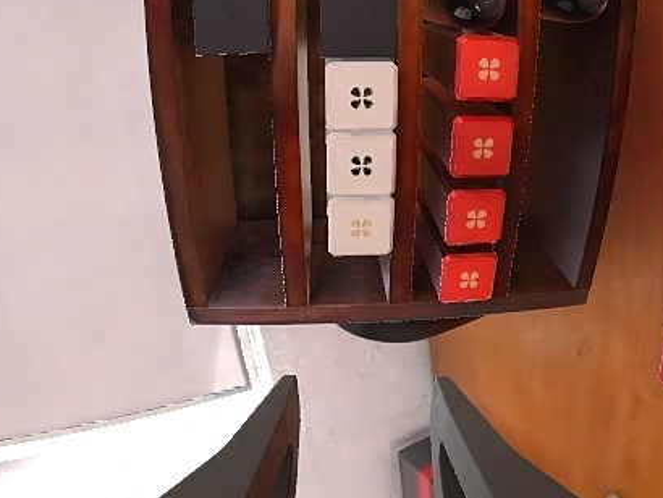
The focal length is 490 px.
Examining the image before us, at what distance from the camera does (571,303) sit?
0.601 feet

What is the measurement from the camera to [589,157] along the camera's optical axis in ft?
0.534

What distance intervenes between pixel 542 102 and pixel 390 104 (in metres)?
0.100

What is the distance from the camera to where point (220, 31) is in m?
0.132

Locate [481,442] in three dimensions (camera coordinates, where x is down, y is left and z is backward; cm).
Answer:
(3.2, -2.4, -7.5)

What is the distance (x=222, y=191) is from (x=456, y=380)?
27.1cm

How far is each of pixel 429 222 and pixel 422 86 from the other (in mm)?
56

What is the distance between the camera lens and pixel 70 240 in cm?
32.3

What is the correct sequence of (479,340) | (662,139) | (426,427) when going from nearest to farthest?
(662,139) → (479,340) → (426,427)

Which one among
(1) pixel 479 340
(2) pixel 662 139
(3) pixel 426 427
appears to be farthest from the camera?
(3) pixel 426 427

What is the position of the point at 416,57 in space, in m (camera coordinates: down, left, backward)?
(-0.057, -0.025, -0.138)

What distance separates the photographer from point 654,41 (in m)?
0.169

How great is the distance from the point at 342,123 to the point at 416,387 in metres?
0.328

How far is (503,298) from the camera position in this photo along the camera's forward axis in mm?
181

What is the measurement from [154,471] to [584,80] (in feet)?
1.386

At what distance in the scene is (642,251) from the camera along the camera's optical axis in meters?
0.206

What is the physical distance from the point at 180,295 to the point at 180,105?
239 mm

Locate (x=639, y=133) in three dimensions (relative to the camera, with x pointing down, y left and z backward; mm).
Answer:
(-51, -142, -192)

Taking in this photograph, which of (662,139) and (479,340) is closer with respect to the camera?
(662,139)

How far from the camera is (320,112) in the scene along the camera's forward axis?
21.9 cm

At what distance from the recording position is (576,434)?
274 millimetres
